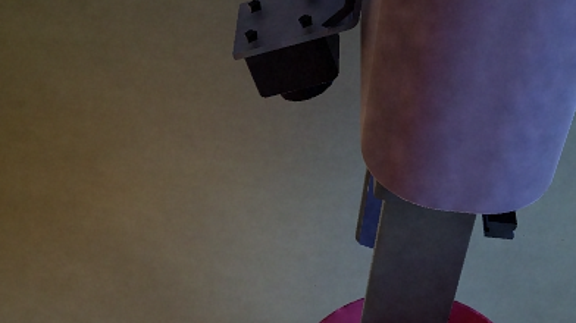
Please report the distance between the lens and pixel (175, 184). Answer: 595 millimetres.
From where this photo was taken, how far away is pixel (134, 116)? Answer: 630 millimetres.
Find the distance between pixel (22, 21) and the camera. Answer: 689 millimetres.
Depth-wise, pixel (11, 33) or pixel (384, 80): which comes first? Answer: Pixel (384, 80).
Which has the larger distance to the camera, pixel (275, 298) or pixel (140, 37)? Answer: Pixel (140, 37).
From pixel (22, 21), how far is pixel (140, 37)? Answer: 68 millimetres.
